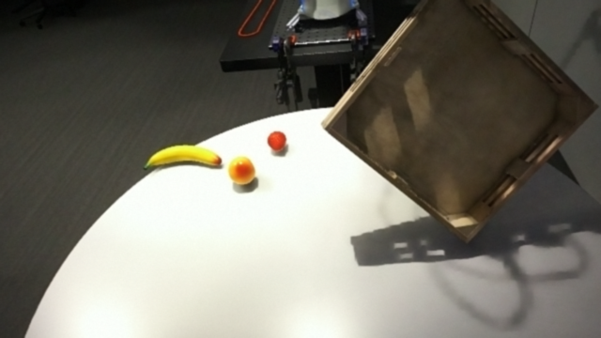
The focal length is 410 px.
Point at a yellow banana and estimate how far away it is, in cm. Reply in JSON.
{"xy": [174, 153], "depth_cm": 94.6}
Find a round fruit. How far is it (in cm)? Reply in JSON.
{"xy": [244, 173], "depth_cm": 83.4}
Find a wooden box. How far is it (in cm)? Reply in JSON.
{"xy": [419, 115], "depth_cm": 64.3}
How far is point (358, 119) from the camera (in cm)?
64.2
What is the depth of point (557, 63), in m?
1.812
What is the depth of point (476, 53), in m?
0.621
